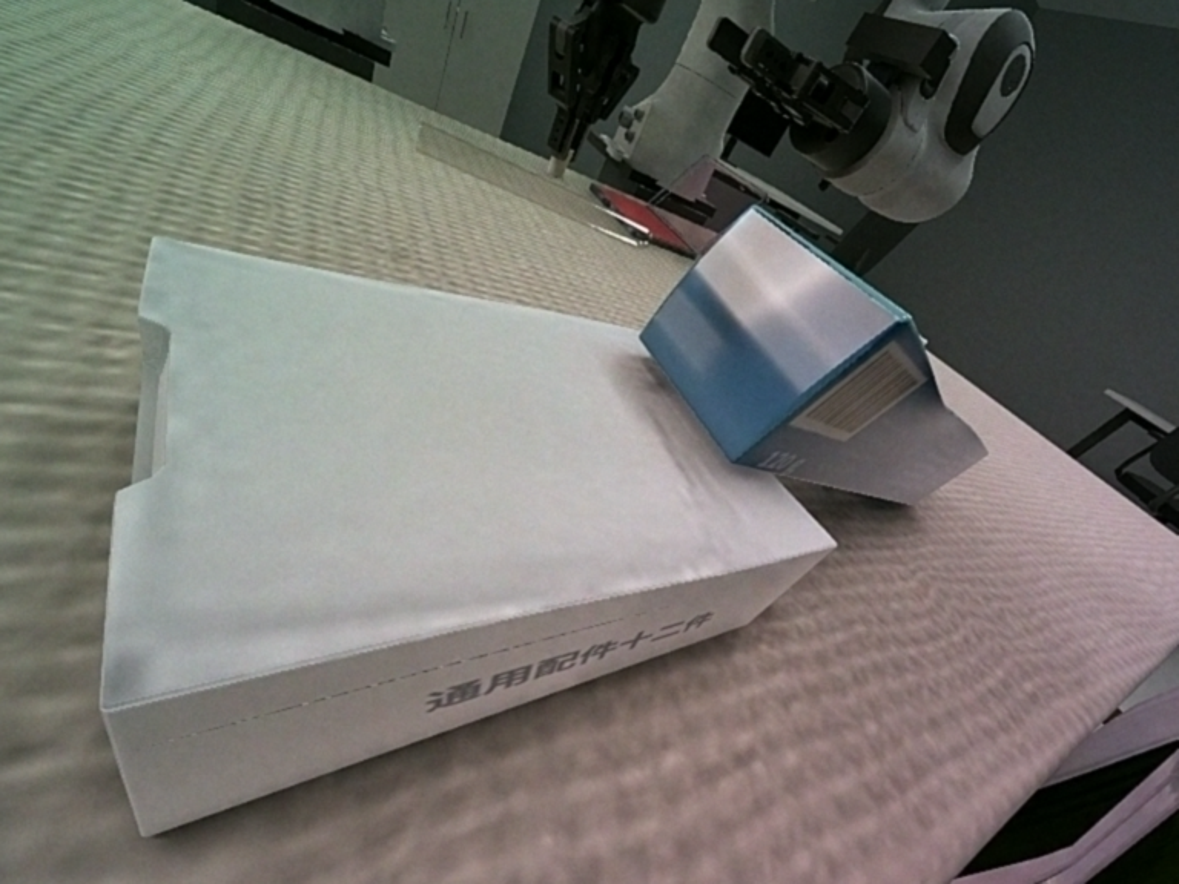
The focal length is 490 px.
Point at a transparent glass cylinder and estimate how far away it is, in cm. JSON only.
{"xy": [479, 163], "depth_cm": 35.3}
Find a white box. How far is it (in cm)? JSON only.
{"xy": [372, 476], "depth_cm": 7.3}
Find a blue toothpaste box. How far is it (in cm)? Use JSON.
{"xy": [769, 402], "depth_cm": 11.4}
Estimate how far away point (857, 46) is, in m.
0.45
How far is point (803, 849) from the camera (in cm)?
10.3
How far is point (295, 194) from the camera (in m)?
0.22
